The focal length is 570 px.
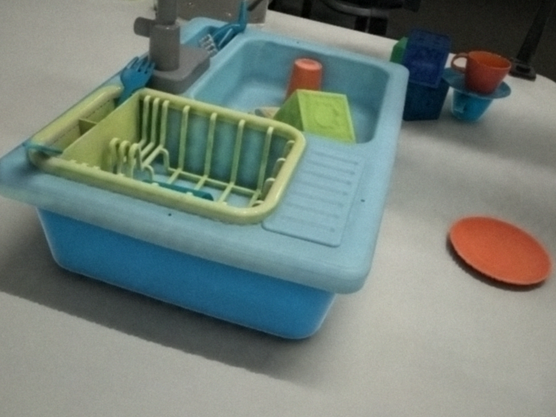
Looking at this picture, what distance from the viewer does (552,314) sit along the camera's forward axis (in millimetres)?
501

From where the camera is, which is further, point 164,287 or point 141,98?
point 141,98

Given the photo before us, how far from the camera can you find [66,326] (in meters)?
0.412

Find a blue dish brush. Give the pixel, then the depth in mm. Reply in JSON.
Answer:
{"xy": [226, 35], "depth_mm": 654}

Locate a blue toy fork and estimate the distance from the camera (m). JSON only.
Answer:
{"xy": [134, 81], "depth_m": 0.495}

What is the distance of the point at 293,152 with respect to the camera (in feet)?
1.458

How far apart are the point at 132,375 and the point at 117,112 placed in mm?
207

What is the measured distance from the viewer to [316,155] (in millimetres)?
463

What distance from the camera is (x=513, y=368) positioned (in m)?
0.443

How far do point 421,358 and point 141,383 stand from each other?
0.208 meters

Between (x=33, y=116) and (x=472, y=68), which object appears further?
(x=472, y=68)

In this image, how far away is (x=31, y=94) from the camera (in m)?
0.673

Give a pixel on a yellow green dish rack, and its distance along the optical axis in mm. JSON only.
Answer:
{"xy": [93, 127], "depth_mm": 434}

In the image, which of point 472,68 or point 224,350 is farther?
point 472,68

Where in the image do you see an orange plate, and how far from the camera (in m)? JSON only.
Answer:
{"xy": [511, 264], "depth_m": 0.544}

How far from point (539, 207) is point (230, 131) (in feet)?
1.220

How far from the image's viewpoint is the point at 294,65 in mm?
631

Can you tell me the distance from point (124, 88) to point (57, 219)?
140mm

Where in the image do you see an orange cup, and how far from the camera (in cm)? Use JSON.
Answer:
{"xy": [475, 72], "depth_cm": 75.4}

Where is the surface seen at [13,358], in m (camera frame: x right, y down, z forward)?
(-0.176, 0.100, 0.385)

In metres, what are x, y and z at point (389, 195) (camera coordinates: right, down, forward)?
(0.120, -0.014, 0.615)

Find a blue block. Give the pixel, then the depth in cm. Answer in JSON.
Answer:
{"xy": [429, 60], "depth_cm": 71.7}

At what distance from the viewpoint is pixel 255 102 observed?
0.658 m
